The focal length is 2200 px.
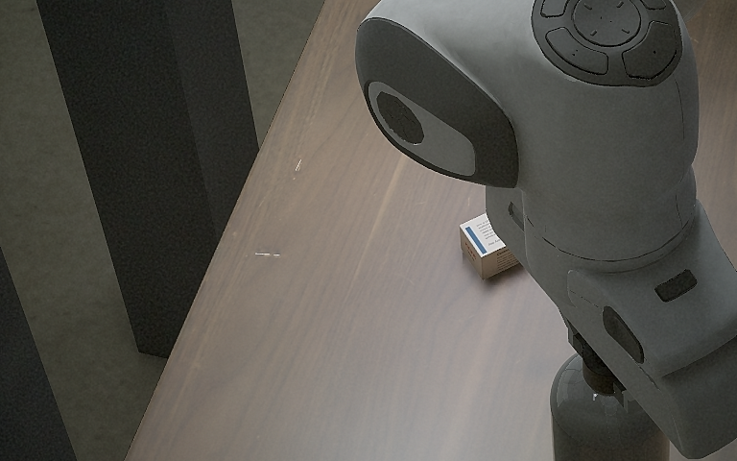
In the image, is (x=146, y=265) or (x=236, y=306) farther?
(x=146, y=265)

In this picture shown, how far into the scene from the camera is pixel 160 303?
2.551m

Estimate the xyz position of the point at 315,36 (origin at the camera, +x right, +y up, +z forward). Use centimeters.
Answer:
(-4.3, 15.7, 177.6)

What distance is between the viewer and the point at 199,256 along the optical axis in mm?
2446

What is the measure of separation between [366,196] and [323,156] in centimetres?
5.3

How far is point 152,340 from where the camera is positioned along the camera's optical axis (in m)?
2.628

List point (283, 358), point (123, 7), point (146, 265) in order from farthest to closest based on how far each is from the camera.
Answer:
point (146, 265), point (123, 7), point (283, 358)

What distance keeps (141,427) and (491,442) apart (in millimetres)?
250

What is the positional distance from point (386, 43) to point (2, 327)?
876 mm

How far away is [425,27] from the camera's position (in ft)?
3.489

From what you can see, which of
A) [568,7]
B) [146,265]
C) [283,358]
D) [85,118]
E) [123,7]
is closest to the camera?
[568,7]

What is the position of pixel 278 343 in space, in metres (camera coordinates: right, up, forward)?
(-0.065, -0.082, 1.602)

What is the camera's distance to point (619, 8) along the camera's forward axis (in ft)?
3.336

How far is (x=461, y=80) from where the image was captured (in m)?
1.053

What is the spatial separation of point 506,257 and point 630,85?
2.025ft

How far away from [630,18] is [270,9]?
6.540ft

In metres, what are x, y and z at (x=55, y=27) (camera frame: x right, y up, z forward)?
(-0.311, 0.201, 2.183)

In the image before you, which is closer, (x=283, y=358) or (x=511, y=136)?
(x=511, y=136)

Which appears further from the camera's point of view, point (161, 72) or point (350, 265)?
point (161, 72)

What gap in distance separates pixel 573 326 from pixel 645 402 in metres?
0.093

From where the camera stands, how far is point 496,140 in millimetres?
1055

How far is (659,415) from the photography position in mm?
1153

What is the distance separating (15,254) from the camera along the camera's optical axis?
2766 mm
